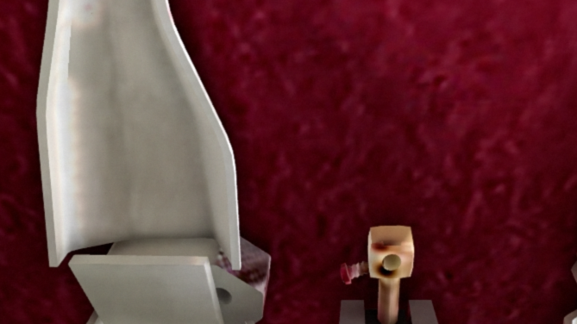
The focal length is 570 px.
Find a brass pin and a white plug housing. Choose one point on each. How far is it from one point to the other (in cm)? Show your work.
Brass pin: at (385, 248), depth ≈ 8.9 cm
White plug housing: at (189, 291), depth ≈ 9.7 cm
Difference in the image plane ≈ 3.4 cm
Depth difference = 9.7 - 8.9 = 0.8 cm
Total distance = sqrt(difference in the image plane^2 + depth difference^2) = sqrt(3.4^2 + 0.8^2) = 3.5 cm
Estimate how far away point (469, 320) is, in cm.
11.8
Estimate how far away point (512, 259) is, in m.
0.111
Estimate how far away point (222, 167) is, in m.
0.090
